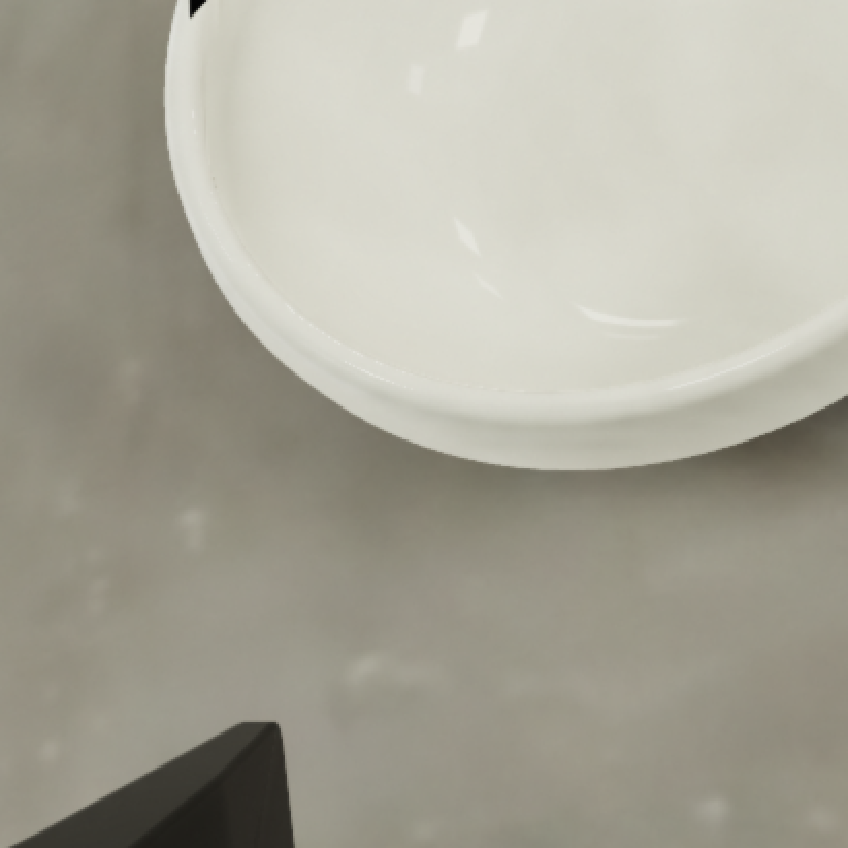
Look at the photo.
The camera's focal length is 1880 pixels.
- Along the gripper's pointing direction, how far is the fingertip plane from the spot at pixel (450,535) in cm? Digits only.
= 12.7
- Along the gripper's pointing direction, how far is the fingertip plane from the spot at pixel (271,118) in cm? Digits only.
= 14.8
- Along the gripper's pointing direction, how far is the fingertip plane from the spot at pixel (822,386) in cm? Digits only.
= 8.5
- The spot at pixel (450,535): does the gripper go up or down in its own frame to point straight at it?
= down
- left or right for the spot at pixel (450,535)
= left
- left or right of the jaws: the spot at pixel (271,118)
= left
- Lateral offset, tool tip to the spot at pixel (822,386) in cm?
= right: 0.9
